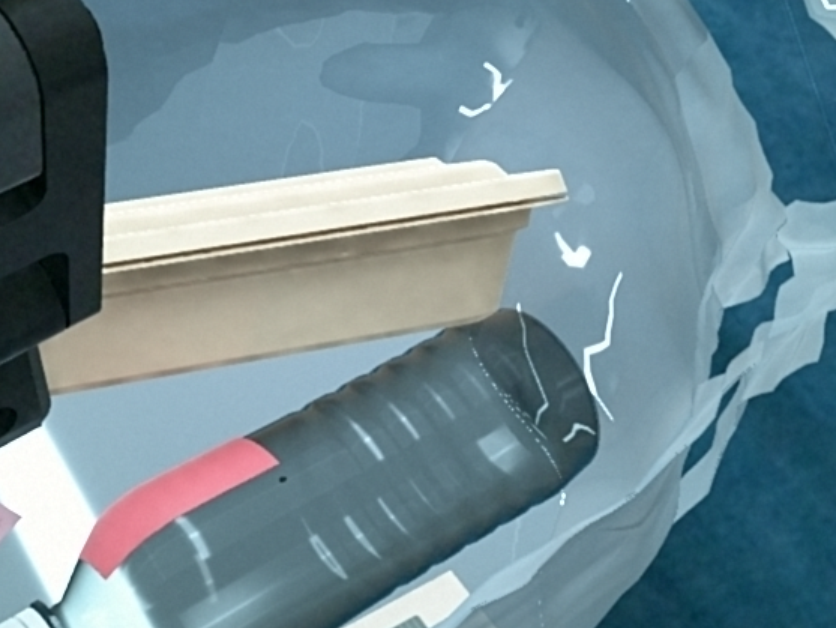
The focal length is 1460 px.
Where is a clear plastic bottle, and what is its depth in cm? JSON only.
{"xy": [233, 603], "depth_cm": 34.7}
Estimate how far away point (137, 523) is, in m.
0.353
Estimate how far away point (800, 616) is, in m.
0.416
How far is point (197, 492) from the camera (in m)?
0.359
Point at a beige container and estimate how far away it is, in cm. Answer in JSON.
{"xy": [293, 298], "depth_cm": 38.1}
